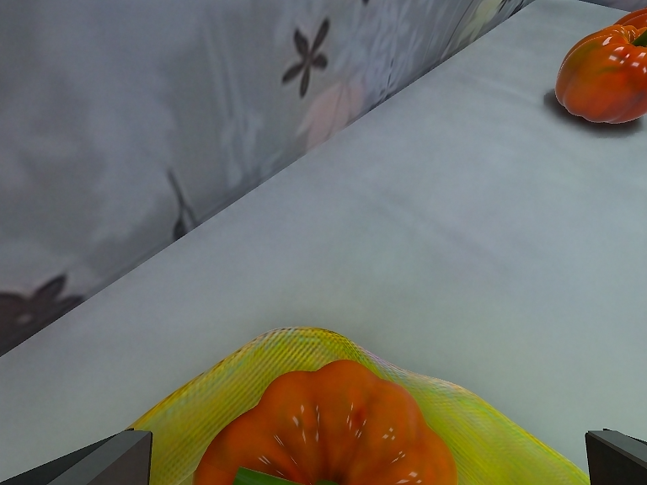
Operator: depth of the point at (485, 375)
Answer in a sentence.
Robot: The camera sees the point at (485, 375) at a depth of 152 millimeters.
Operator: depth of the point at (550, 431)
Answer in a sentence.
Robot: The camera sees the point at (550, 431) at a depth of 138 millimeters.
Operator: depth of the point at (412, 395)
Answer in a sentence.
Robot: The camera sees the point at (412, 395) at a depth of 105 millimeters.
